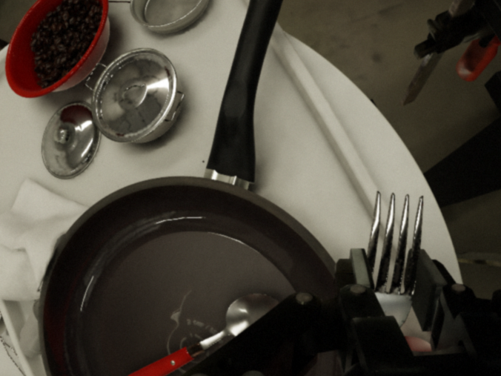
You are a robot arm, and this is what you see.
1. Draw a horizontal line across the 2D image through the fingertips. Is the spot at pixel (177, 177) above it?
Yes.
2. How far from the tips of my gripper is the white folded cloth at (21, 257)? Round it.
36 cm.
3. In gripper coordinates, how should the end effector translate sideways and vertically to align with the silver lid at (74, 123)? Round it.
Left by 30 cm; up by 6 cm.
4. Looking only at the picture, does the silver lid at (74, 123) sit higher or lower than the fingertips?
Higher.
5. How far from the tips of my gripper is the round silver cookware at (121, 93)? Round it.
30 cm.
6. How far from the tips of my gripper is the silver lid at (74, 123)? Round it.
37 cm.
